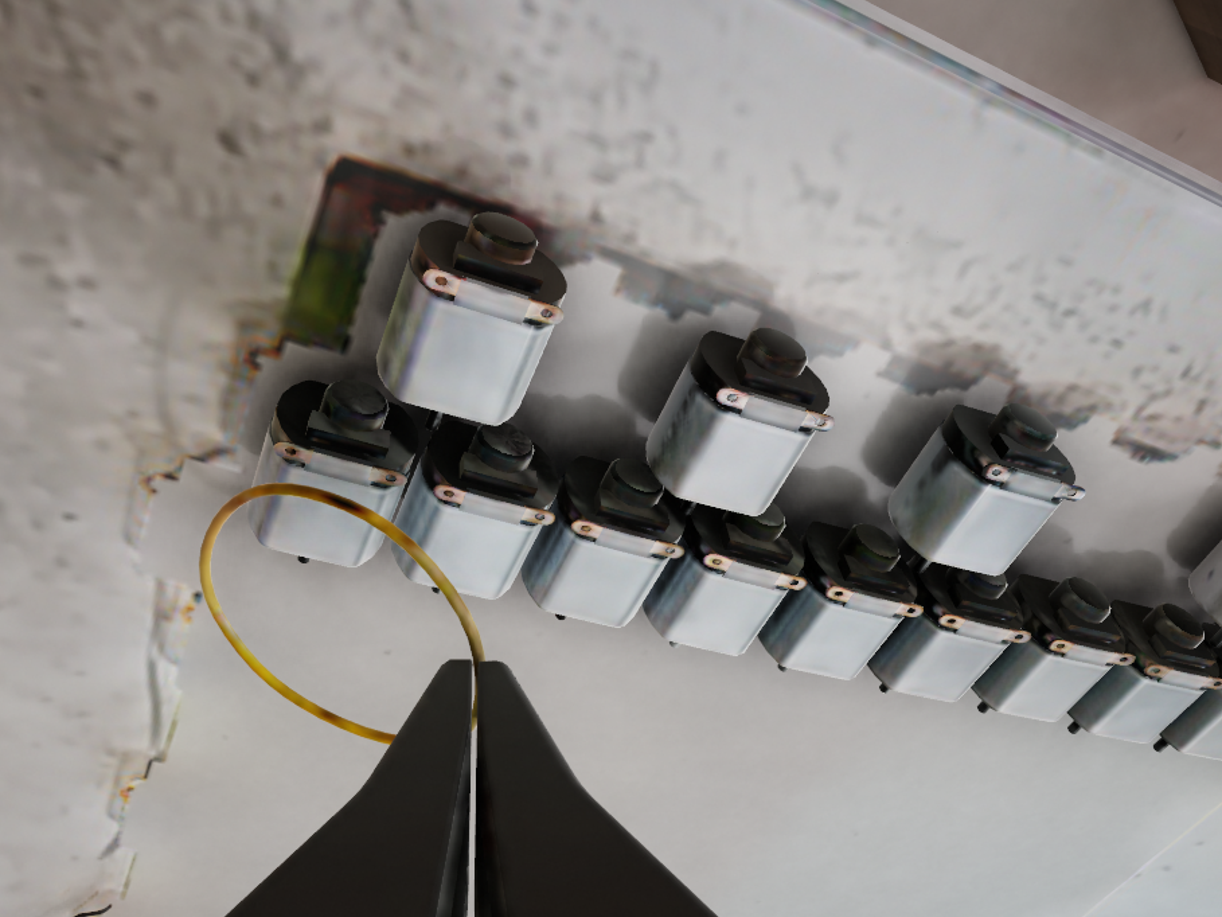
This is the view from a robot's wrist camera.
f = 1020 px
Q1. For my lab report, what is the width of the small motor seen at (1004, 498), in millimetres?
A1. About 25 mm

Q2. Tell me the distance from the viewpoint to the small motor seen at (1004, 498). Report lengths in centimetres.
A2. About 14.0 cm

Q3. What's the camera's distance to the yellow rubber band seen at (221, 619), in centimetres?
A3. About 13.4 cm

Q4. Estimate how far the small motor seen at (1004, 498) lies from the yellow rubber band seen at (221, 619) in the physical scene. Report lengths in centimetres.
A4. About 10.7 cm

